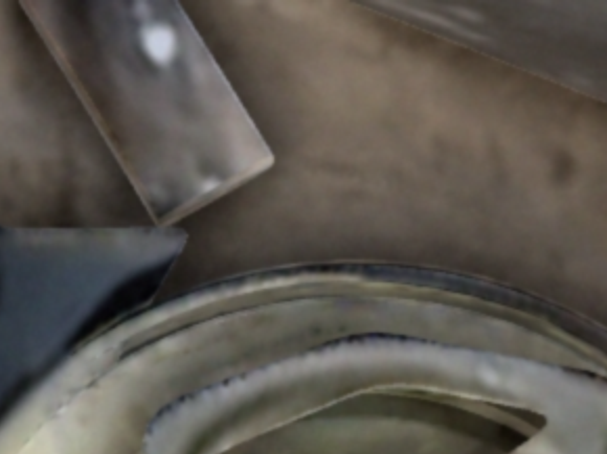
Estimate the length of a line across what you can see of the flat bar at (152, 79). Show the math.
Physical size ≈ 1.9 cm
Endpoints: (92, 117), (207, 46)
Size in pixels = √((207 - 92)² + (117 - 46)²) = 135 px
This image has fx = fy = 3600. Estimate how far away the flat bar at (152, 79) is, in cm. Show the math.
Depth = focal length · physical size / size in pixels = 3600 · 1.9 / 135 = 50.7 cm
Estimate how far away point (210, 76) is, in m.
0.505
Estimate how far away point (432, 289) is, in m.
0.491
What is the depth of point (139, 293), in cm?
49.0
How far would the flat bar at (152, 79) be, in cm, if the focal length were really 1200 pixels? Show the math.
Depth = focal length · physical size / size in pixels = 1200 · 1.9 / 135 = 16.9 cm
